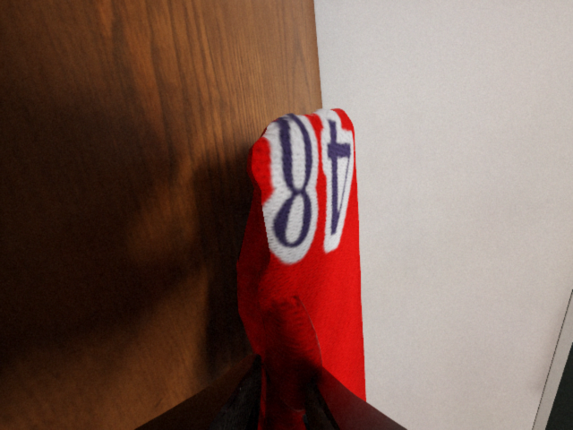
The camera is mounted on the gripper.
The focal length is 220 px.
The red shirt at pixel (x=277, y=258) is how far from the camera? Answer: 66 millimetres
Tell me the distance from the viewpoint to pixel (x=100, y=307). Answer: 99 millimetres
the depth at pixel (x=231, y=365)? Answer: 179 millimetres
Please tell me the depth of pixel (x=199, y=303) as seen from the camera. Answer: 149 millimetres
